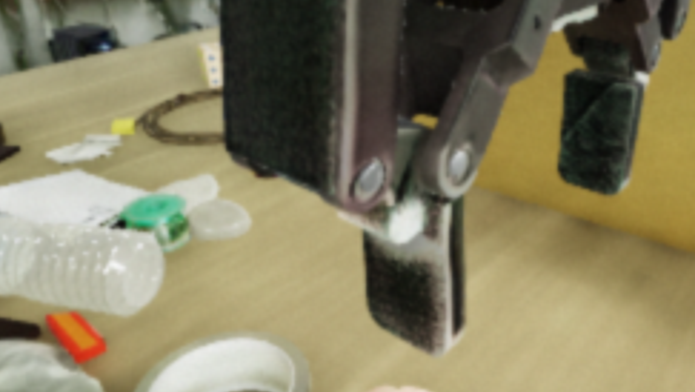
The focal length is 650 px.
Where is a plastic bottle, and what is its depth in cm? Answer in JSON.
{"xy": [112, 256], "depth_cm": 44.7}
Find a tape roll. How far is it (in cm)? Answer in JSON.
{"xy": [210, 370], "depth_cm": 39.3}
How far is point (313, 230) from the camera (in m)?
0.58
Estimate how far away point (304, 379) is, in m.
0.36
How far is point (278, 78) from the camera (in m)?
0.09
